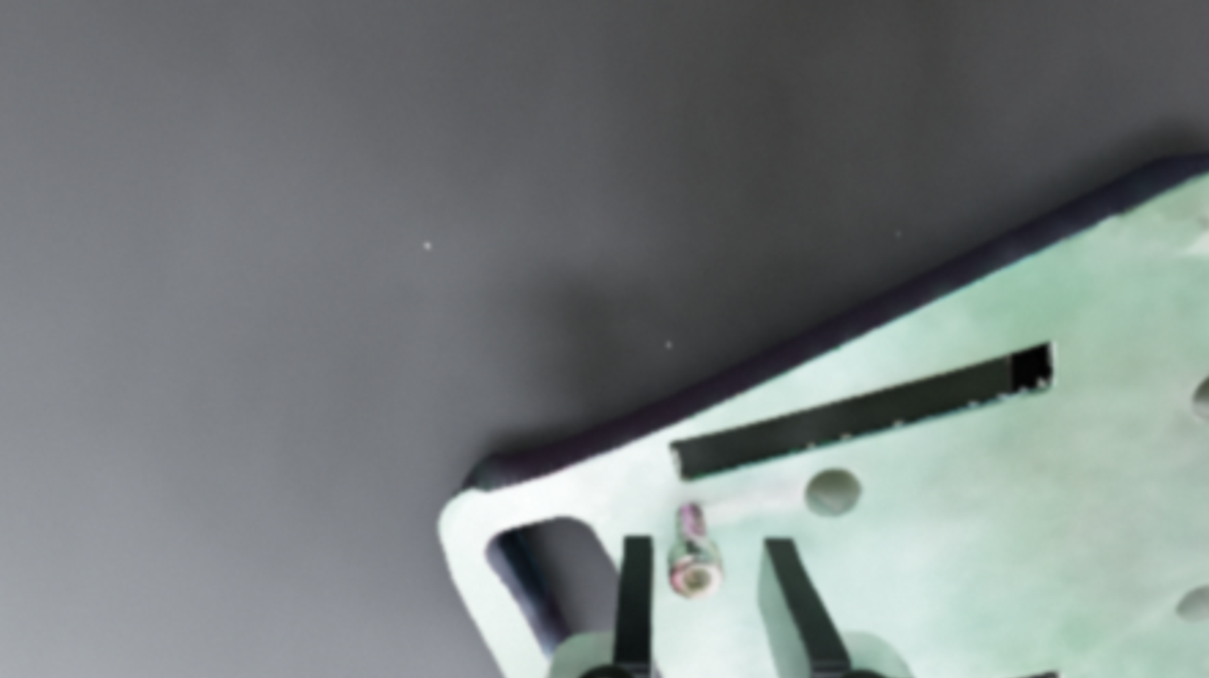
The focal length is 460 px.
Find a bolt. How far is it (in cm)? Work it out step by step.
Pixel: (696, 580)
Edge pixels: (696, 506), (696, 598)
Span in pixels = 598 - 506 = 92 px
Actual span ≈ 2.3 cm
Distance = focal length * actual span / span in pixels = 460 * 2.3 / 92 = 11.5 cm
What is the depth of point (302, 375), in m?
0.14
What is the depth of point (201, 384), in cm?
13.5
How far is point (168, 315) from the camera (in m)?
0.13
